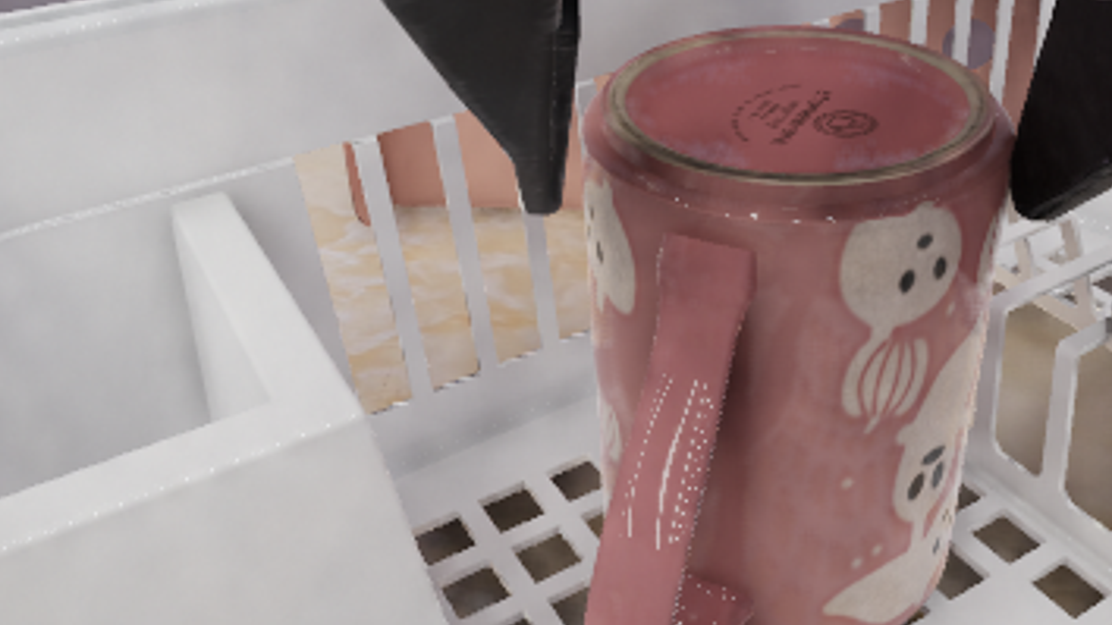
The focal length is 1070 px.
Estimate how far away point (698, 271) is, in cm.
18.7
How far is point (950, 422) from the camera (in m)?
0.22
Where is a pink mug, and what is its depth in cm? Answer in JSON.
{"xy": [827, 196], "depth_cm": 18.3}
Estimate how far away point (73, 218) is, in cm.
23.0
